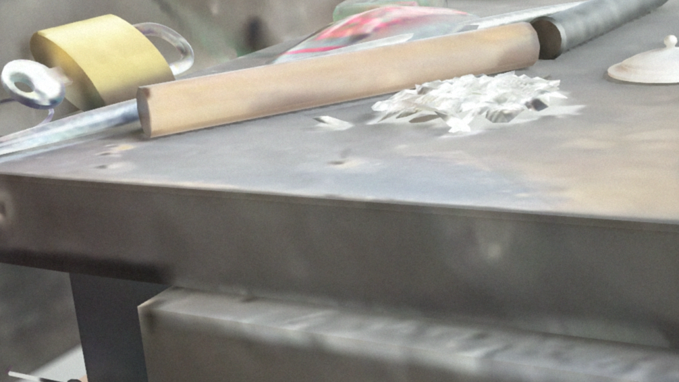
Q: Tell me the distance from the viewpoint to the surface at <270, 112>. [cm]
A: Its depth is about 26.8 cm.
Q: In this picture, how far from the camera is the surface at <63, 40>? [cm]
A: It's about 27.6 cm away.
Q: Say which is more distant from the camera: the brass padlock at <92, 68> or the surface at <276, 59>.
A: The surface at <276, 59> is further.
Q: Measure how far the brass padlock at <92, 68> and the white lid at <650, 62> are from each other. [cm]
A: 12.6 cm or so.
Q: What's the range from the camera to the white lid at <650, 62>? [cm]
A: Approximately 27.0 cm.
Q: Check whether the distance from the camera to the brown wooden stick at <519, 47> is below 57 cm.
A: Yes.
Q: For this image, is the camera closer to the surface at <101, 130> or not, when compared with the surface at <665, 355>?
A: No.
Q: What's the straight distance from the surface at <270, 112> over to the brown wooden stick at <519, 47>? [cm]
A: 6.5 cm or so.
